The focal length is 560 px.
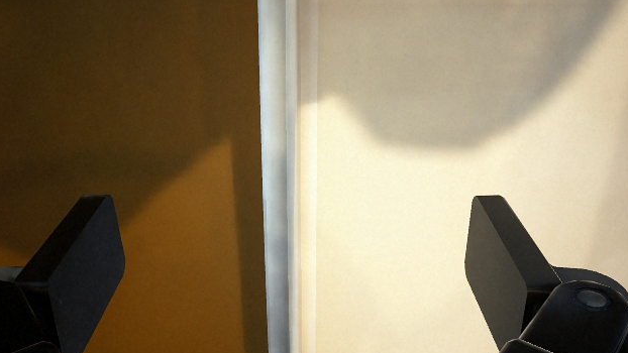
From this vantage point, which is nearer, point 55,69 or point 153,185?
point 55,69

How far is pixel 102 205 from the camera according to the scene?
0.124 meters

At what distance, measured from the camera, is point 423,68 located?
0.252 m

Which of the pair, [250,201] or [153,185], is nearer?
[153,185]

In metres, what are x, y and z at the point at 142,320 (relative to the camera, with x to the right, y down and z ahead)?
(-0.083, 0.070, 0.275)

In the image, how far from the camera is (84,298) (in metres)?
0.113

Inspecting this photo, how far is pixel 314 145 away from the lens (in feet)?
0.850

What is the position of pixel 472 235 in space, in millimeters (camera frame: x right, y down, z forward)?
(37, 14, 132)

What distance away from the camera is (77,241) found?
110 mm

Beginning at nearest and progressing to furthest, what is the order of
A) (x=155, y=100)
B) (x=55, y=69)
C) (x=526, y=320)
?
(x=526, y=320)
(x=55, y=69)
(x=155, y=100)

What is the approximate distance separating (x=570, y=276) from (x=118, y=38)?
18.6cm

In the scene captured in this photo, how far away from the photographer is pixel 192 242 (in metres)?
0.271

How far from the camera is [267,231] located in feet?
0.327

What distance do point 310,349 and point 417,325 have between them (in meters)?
0.060

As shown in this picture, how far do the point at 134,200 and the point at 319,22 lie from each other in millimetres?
113

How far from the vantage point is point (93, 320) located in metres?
0.118

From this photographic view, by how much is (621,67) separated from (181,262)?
0.741 feet

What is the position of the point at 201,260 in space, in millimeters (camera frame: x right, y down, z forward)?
(-55, 41, 276)

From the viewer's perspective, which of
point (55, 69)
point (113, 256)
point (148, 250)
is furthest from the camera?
point (148, 250)

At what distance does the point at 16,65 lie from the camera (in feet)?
0.693

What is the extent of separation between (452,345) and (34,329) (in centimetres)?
27.1

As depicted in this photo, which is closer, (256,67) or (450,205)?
(256,67)

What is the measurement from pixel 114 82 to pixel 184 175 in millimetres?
53
